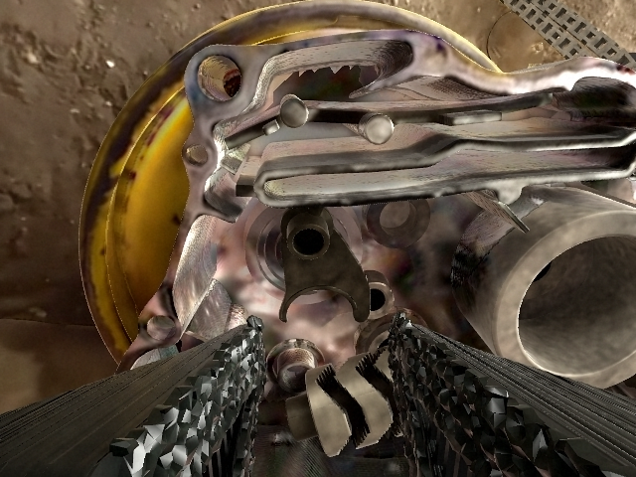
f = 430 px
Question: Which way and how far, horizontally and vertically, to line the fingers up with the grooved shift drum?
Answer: 1.5 centimetres right, 6.0 centimetres down

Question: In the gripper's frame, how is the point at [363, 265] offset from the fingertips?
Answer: 1.8 centimetres right, 1.4 centimetres down, 8.6 centimetres forward

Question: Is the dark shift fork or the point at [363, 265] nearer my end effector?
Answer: the dark shift fork

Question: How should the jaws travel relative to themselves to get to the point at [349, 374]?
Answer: 1.0 centimetres right, 4.8 centimetres down, 5.2 centimetres forward

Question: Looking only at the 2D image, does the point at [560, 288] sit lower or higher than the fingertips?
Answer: higher

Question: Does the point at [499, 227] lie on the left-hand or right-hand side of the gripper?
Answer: right

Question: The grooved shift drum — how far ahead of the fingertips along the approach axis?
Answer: about 4.4 centimetres

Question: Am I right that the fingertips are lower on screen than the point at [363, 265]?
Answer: yes

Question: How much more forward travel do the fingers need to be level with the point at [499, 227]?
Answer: about 6.9 centimetres

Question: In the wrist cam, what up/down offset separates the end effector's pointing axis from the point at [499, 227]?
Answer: 1.0 centimetres up

